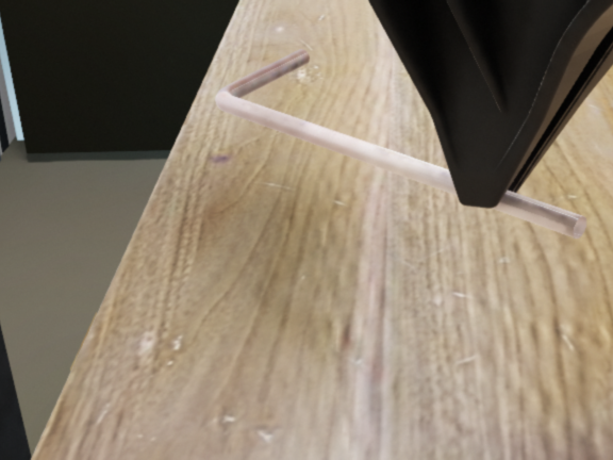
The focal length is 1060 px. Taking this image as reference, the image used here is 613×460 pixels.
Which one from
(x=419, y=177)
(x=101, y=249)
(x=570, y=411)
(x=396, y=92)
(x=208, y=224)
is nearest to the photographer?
(x=419, y=177)

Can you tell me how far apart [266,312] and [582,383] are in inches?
4.51

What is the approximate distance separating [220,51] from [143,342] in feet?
1.004

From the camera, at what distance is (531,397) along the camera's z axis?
0.336 meters

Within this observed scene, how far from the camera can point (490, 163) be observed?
28.0 cm

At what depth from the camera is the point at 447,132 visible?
285 mm

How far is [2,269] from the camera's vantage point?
216.4 centimetres

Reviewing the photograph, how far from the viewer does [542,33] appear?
25.0cm

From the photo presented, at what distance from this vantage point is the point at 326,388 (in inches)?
13.62

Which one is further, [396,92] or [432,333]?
[396,92]

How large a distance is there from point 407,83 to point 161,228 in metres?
0.191

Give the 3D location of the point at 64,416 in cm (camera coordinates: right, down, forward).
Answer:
(-7.8, 6.0, 34.0)

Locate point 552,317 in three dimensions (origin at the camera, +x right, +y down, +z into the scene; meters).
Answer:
(0.087, 0.031, 0.374)

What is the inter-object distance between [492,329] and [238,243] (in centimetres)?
11.6

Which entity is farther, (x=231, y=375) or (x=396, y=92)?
(x=396, y=92)

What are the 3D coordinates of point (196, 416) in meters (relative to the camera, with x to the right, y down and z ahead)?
(-0.035, 0.059, 0.337)

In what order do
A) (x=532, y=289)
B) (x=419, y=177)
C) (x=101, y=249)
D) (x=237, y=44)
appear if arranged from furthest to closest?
(x=101, y=249), (x=237, y=44), (x=532, y=289), (x=419, y=177)

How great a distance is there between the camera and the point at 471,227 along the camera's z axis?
0.434 metres

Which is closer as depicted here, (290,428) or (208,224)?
(290,428)

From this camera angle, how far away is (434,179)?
0.303m

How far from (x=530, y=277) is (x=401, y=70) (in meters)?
0.227

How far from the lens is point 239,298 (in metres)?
0.397
